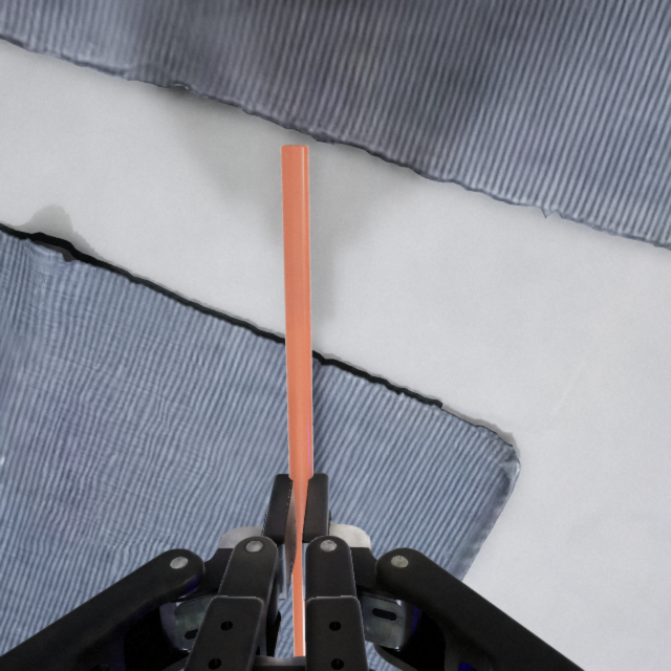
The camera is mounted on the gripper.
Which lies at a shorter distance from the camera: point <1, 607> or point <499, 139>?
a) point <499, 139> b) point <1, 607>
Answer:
a
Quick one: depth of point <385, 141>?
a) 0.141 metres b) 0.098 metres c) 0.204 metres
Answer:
c
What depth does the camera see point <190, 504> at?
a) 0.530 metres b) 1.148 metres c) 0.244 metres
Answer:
c
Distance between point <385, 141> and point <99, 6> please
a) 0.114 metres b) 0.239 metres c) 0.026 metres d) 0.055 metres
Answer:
a
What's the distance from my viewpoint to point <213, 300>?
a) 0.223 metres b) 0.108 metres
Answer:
a
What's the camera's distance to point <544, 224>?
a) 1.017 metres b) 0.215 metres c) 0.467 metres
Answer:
b
